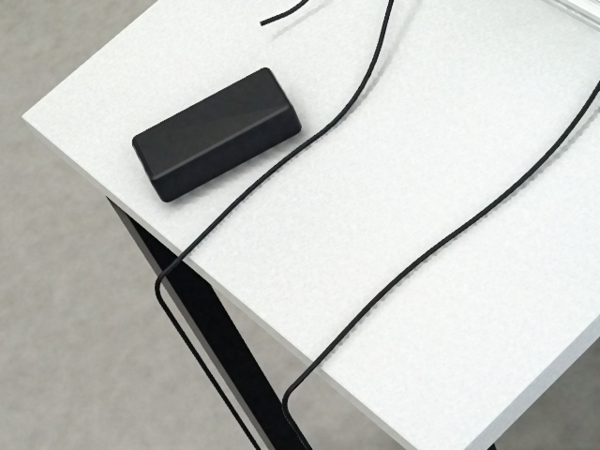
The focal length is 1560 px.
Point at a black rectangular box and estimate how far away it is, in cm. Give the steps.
Location: (209, 127)
Edge pixels: (145, 172), (287, 96)
Size in pixels = sqrt((287 - 145)^2 + (172 - 96)^2) = 161 px
Real size ≈ 12.9 cm
Depth = focal length * real size / size in pixels = 1560 * 12.9 / 161 = 125.0 cm
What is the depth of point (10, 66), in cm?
241.7
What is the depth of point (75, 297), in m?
2.107
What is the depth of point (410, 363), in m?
1.114
